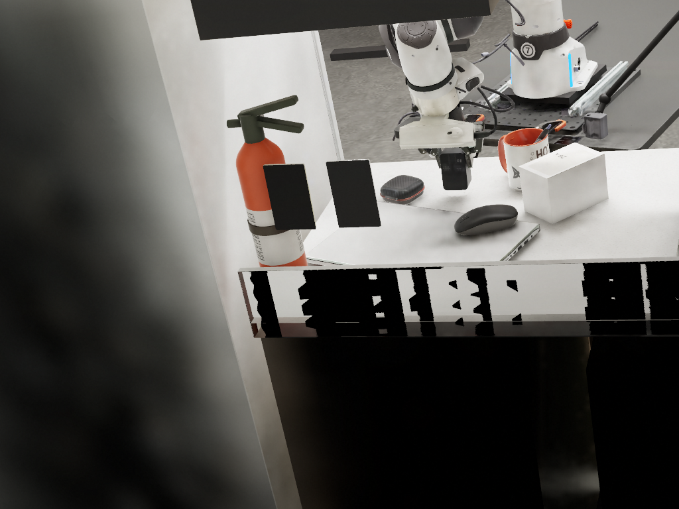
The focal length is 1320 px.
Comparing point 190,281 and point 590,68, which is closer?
point 190,281

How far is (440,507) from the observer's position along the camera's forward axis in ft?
7.652

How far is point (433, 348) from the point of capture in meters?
2.173

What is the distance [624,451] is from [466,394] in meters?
0.292

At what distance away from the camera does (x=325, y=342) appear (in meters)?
2.229

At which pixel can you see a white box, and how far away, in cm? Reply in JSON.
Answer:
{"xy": [562, 187], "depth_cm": 233.8}

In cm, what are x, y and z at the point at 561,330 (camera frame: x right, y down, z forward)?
(34.9, 12.0, 208.7)

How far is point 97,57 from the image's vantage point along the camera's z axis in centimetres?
211.3

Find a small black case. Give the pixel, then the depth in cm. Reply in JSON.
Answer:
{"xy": [400, 188], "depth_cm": 253.2}

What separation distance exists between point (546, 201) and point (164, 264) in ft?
2.227

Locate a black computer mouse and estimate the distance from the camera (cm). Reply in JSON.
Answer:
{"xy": [472, 219], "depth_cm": 232.7}

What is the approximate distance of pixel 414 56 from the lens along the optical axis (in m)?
2.228

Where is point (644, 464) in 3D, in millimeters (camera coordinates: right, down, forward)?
(516, 355, 2239)

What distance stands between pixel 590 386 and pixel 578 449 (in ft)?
1.493

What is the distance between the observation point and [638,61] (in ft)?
8.898

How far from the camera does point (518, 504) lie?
7.478ft

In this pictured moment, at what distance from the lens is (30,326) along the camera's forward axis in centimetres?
243.5

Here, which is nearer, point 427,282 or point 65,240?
point 427,282

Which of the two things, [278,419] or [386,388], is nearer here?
[386,388]

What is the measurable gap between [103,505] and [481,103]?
1231 mm
